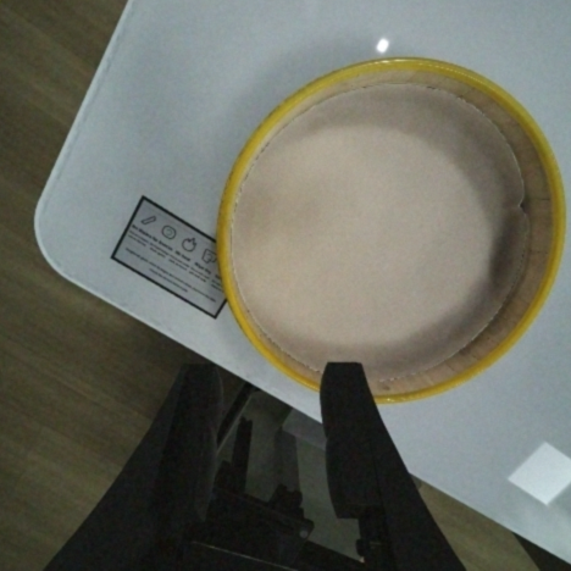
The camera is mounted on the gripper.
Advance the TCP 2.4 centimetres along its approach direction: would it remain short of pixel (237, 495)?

no

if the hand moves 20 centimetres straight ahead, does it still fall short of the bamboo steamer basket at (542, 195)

no

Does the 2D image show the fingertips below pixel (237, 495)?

no

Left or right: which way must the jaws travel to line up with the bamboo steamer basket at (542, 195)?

right

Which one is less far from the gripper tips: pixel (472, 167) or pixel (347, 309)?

pixel (347, 309)

